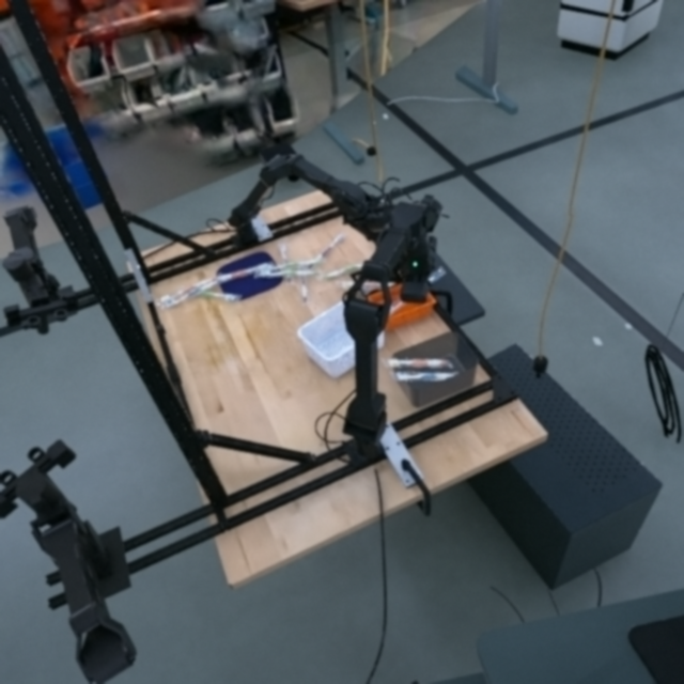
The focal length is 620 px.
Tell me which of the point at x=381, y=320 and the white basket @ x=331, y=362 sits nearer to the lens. the point at x=381, y=320
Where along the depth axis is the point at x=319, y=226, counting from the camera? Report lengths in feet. 6.8 ft
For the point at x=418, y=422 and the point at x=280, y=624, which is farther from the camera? the point at x=280, y=624
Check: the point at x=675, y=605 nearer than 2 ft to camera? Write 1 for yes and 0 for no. 0
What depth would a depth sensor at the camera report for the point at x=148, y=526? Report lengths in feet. 7.3 ft
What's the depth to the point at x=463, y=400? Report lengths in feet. 4.9 ft
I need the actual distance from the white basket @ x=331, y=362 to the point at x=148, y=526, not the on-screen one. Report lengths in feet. 3.7 ft
